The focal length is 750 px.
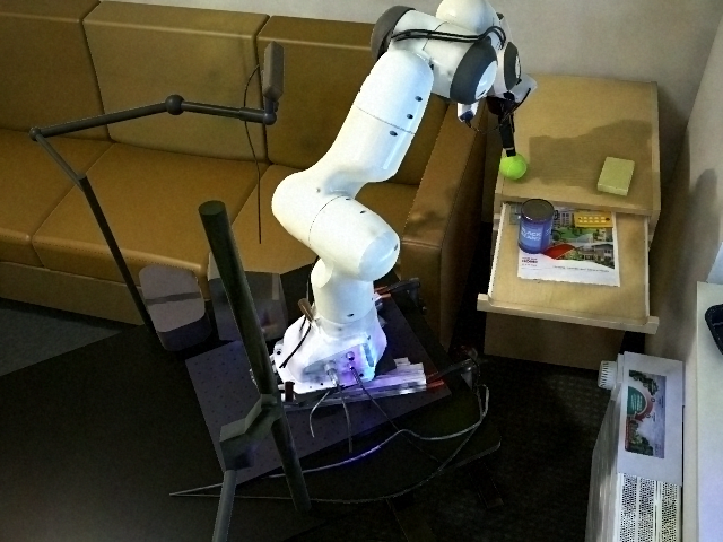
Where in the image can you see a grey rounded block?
(166,302)

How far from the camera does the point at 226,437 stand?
1079 millimetres

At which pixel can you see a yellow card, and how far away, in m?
(581, 217), 1.840 m

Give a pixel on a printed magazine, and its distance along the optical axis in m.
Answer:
[590, 261], 1.746 m

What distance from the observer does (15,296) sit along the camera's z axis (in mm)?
2587

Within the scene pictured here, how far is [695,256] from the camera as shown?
5.726ft

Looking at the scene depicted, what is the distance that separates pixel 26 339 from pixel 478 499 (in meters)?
1.638

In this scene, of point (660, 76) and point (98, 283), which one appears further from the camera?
point (98, 283)

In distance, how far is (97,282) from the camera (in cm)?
237.5

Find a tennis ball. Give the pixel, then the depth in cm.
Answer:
(510, 171), 186.8 cm

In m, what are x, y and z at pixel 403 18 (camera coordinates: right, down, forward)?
(0.069, -0.409, 1.217)

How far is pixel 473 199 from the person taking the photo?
2328mm

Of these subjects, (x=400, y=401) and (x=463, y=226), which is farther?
(x=463, y=226)

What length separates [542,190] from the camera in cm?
187.4

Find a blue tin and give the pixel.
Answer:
[533, 230]

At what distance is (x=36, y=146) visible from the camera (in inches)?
103.02

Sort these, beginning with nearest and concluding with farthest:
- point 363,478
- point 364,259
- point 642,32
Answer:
1. point 364,259
2. point 363,478
3. point 642,32

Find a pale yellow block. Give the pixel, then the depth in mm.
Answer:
(620, 169), 1871 mm

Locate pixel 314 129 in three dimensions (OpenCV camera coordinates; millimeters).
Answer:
(-146, -442, 2343)

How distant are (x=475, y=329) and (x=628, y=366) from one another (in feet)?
2.915

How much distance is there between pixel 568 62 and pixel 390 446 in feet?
4.311

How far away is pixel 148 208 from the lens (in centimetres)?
233.1

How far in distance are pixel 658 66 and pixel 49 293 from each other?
2018 mm
